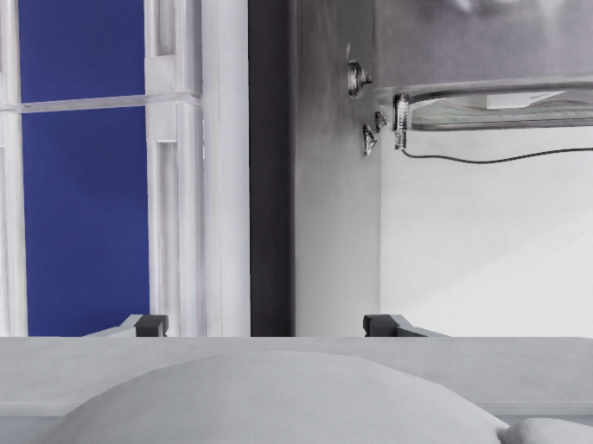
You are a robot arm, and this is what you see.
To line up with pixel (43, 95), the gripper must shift left.
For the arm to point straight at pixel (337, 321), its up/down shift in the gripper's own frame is 7 cm down.
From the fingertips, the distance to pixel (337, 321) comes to 22 cm.
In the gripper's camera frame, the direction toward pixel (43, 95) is up.
